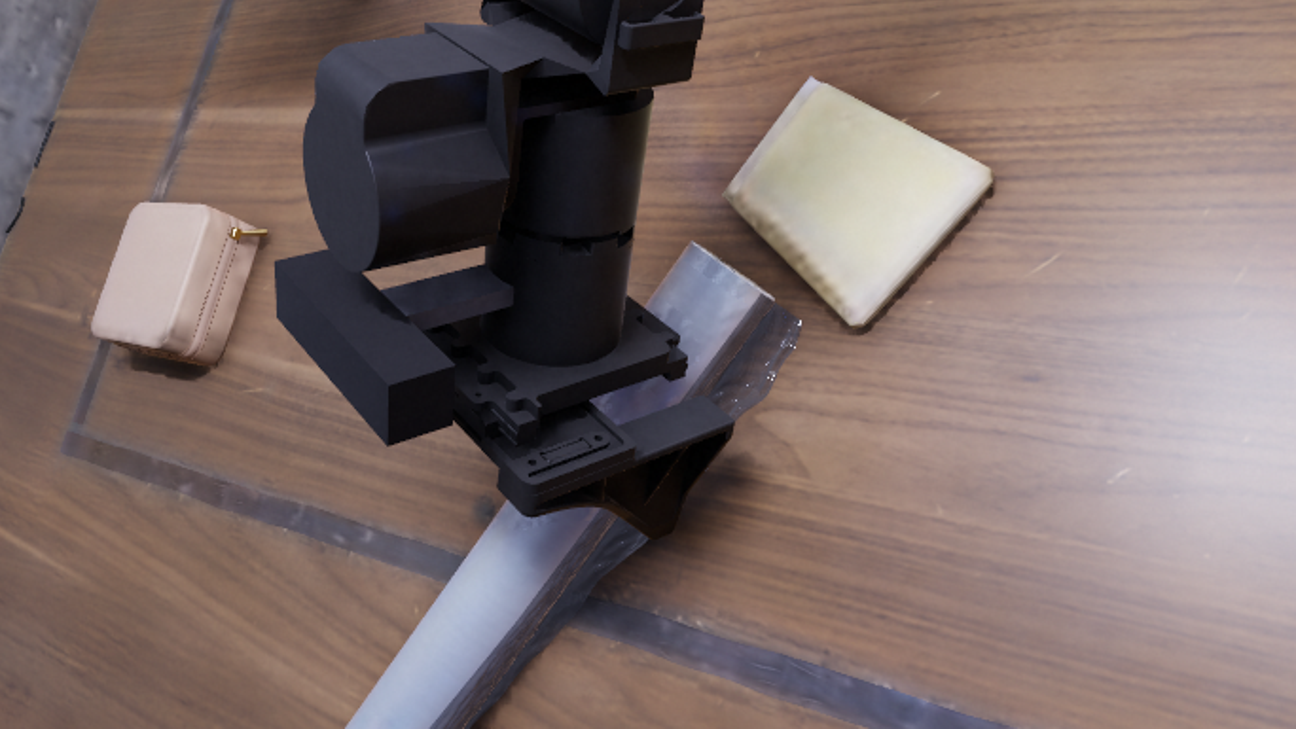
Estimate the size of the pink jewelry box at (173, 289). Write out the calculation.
Actual span ≈ 10.8 cm
Edges: (150, 355), (205, 204)
Apparent span = √((205 − 150)² + (355 − 204)²) = 161 px
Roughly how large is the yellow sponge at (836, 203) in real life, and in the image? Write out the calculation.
Actual span ≈ 7.8 cm
Edges: (785, 261), (906, 125)
Apparent span = √((906 − 785)² + (261 − 125)²) = 182 px
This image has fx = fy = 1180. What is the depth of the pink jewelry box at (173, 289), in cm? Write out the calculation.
Distance from the camera = focal length × actual span / apparent span = 1180 × 10.8 / 161 = 79.2 cm
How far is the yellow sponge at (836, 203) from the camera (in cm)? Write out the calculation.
Distance from the camera = focal length × actual span / apparent span = 1180 × 7.8 / 182 = 50.6 cm
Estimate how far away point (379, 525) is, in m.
0.647
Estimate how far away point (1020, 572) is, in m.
0.436
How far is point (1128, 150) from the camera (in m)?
0.460
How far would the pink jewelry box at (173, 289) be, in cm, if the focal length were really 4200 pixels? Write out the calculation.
Distance from the camera = focal length × actual span / apparent span = 4200 × 10.8 / 161 = 281.7 cm
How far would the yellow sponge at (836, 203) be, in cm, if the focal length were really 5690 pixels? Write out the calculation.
Distance from the camera = focal length × actual span / apparent span = 5690 × 7.8 / 182 = 243.9 cm
